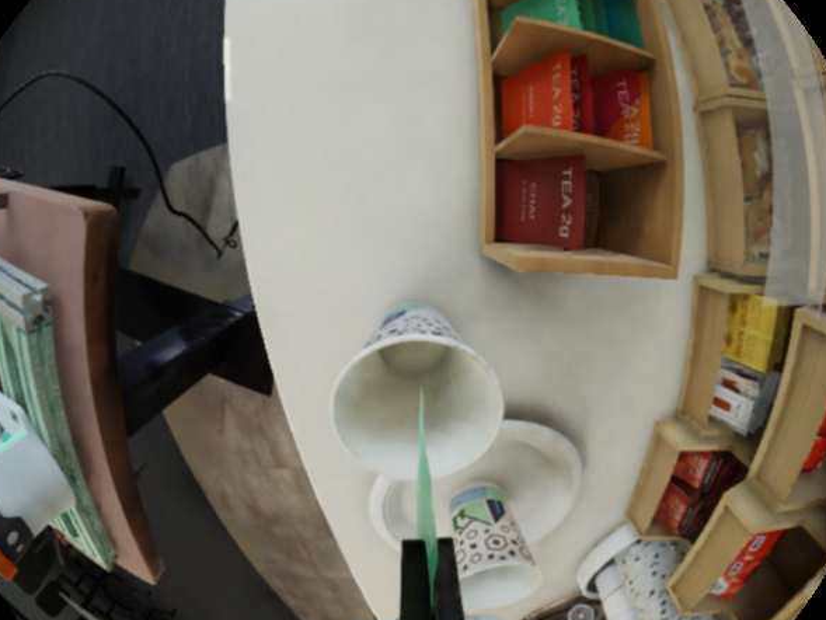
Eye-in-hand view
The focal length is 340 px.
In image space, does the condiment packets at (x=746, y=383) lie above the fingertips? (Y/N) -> Y
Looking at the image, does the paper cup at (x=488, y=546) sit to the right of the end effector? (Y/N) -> Y
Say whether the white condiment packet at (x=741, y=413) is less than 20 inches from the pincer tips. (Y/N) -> Y
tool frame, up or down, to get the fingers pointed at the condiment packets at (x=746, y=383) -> Down
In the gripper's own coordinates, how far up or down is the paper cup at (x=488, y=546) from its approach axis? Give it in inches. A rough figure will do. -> Down: 6 inches
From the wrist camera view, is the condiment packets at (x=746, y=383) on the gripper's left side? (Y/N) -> N
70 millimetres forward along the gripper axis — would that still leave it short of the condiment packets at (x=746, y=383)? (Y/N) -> Y
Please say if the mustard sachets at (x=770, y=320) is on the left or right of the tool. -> Right
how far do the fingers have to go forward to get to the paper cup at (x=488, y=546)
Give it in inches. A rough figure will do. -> 4 inches
